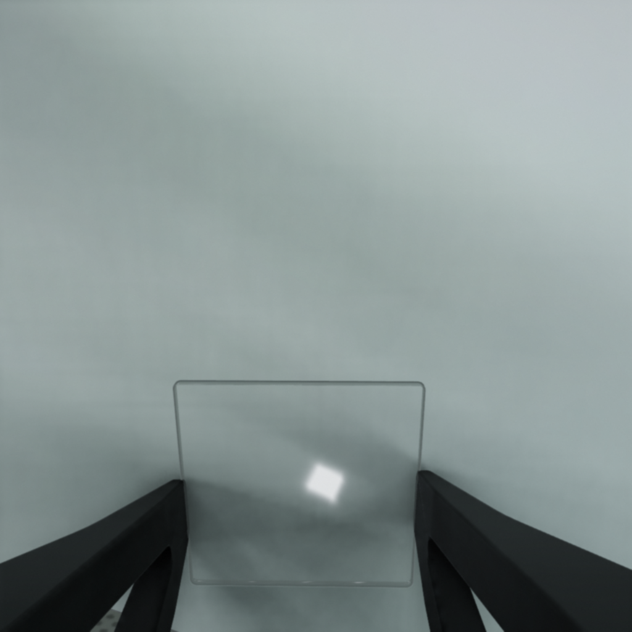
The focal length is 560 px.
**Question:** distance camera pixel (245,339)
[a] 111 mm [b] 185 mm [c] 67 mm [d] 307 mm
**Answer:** [a] 111 mm

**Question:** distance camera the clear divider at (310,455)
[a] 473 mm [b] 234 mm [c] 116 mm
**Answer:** [c] 116 mm

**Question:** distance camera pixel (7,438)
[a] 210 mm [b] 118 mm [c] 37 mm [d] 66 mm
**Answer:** [b] 118 mm

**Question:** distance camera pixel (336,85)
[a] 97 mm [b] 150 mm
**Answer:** [a] 97 mm

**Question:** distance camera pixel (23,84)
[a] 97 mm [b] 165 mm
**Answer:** [a] 97 mm

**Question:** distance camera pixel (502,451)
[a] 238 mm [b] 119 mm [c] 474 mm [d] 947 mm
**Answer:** [b] 119 mm

